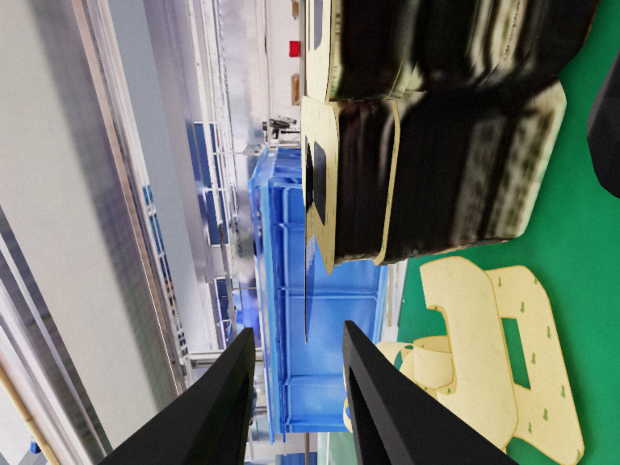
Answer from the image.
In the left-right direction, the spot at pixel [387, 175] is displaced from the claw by 0.042 meters right.
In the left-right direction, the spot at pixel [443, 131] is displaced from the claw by 0.063 meters right.
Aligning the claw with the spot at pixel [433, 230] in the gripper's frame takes 0.067 meters right and 0.018 meters up.
